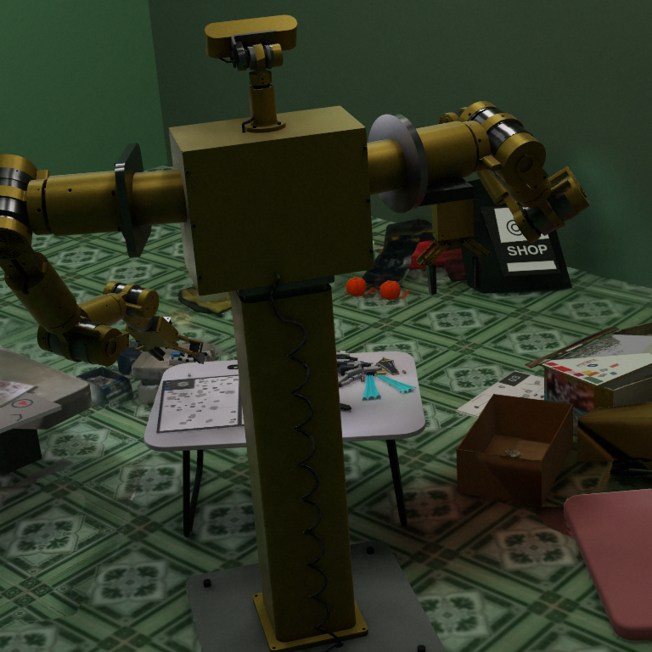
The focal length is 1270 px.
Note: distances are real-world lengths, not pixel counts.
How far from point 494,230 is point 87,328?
200.0cm

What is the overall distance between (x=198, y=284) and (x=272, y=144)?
0.872 ft

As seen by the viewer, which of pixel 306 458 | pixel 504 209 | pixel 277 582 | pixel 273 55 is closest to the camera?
pixel 273 55

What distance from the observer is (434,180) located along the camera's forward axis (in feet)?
7.344

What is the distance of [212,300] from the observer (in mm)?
4165

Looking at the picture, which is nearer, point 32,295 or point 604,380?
point 32,295

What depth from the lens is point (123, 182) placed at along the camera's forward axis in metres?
2.045

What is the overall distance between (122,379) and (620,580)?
1.597 m

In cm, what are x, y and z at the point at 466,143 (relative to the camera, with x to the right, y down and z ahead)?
(24.8, -32.3, 223.8)

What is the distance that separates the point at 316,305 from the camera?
7.185ft

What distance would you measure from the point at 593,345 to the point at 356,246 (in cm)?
132.0

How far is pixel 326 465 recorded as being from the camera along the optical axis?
91.12 inches

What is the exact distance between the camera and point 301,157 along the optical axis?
207.8cm

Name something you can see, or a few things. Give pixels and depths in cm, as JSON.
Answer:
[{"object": "small open box", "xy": [103, 390], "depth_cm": 350.4}, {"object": "brown cardboard box", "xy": [514, 477], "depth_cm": 290.2}, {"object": "instruction sheet", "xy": [195, 402], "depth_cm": 289.2}]

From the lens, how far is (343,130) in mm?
2080

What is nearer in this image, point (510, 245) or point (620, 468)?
point (620, 468)

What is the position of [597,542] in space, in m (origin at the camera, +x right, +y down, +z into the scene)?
(0.576, 0.459, 2.689)

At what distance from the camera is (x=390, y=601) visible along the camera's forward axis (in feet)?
8.386
